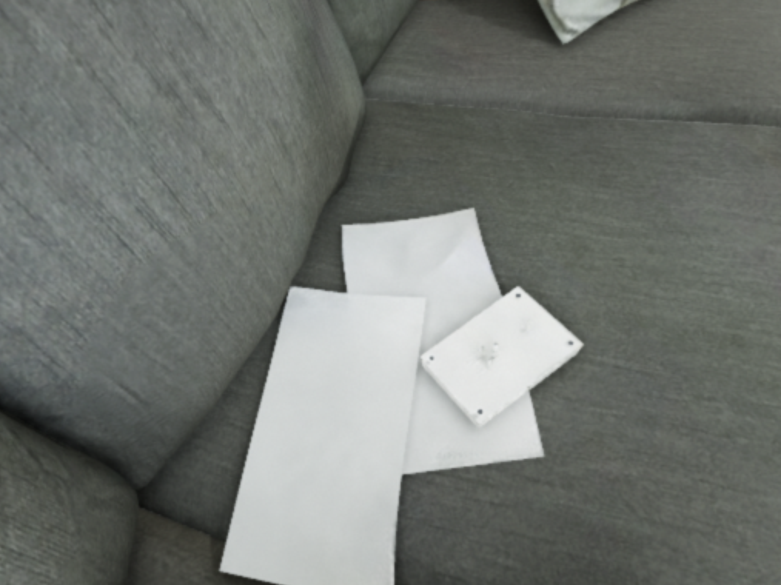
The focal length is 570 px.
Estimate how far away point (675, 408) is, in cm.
47.2
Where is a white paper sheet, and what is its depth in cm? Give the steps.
Location: (325, 513)
Opposite edges: (252, 435), (404, 452)
Size in pixels = √((404 − 252)² + (452 − 435)²) = 153 px
True size ≈ 13.8 cm
Depth = focal length × true size ÷ size in pixels = 570 × 13.8 ÷ 153 = 51.4 cm
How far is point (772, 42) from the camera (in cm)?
72.8
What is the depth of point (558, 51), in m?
0.78
